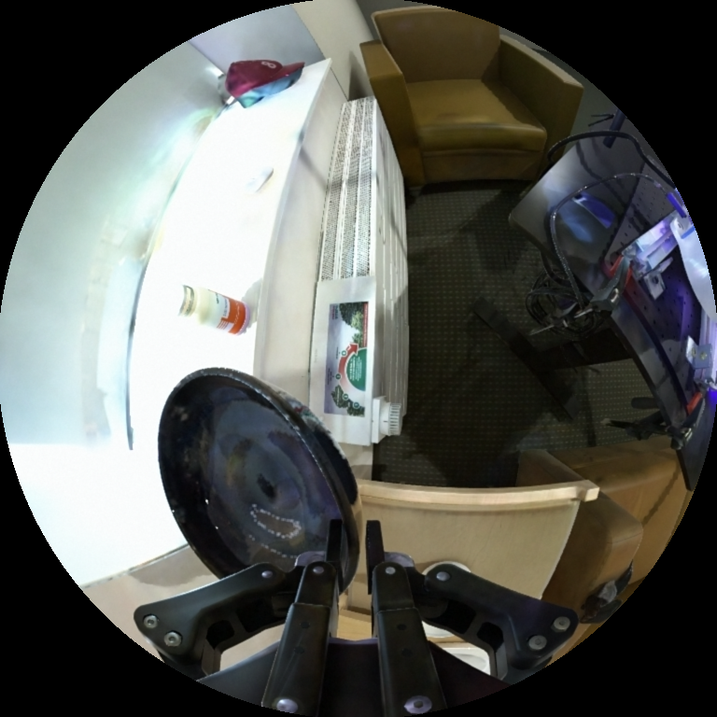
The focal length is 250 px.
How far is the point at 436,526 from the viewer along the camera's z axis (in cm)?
28.1

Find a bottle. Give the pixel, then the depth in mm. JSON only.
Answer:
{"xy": [192, 309], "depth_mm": 223}

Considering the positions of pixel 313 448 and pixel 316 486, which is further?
pixel 316 486

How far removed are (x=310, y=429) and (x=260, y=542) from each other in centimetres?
15.8

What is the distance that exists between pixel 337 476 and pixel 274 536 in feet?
0.440

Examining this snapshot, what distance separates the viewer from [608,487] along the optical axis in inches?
13.53

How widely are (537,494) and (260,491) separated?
13.24 inches

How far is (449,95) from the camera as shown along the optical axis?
1.930 feet

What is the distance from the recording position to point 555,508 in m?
0.227

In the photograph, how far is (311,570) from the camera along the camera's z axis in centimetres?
6.6

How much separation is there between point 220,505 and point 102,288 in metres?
0.483

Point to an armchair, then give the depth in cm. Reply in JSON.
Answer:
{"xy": [438, 111], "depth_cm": 59.8}

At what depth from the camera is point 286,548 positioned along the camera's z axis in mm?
160

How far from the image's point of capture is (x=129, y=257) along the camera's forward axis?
340 millimetres

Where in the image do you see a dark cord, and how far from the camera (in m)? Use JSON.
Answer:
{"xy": [560, 203], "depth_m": 0.201}

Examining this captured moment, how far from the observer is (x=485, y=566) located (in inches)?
9.68

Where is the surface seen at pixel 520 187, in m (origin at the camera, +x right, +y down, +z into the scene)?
(0.803, -0.850, 0.842)

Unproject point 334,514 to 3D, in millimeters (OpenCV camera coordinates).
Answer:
(-17, 108, 149)

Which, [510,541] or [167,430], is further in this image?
[510,541]

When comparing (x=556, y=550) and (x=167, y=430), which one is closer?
(x=167, y=430)

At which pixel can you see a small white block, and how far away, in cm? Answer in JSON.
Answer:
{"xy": [257, 181], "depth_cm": 31.7}
